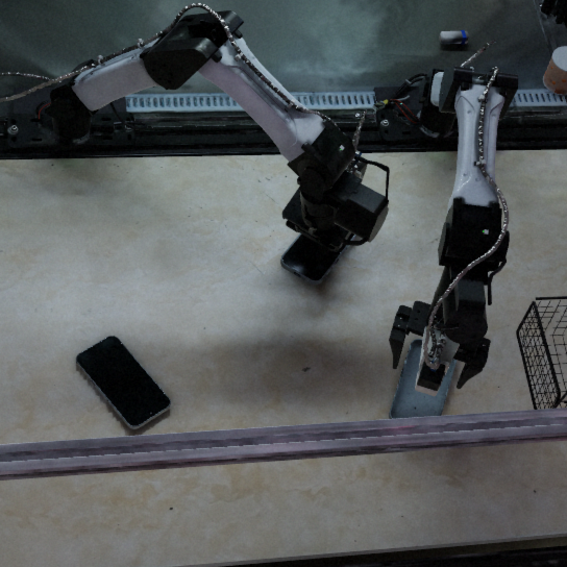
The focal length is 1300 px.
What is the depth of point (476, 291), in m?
1.702
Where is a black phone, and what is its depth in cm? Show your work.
Pixel: (130, 395)
Edge pixels: (104, 397), (142, 365)
Span in pixels = sqrt((142 - 104)**2 + (397 - 365)**2) = 50 px
True span ~ 7.3 cm
Depth = focal length * true span / span in pixels = 1300 * 7.3 / 50 = 189.8 cm
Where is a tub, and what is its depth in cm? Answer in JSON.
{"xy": [556, 77], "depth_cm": 230.1}
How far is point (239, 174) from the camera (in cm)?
211.8
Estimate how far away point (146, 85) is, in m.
1.872
